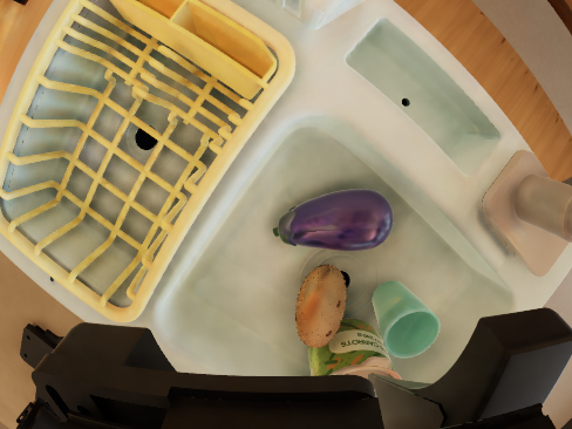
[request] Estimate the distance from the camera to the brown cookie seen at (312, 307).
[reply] ~19.0 centimeters
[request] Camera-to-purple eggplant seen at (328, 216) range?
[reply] ~18.5 centimeters
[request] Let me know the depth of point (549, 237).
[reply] ~15.9 centimeters
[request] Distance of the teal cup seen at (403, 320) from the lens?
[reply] ~22.5 centimeters
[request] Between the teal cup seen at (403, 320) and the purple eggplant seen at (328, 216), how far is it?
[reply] ~11.1 centimeters
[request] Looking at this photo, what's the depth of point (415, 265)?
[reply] ~23.3 centimeters
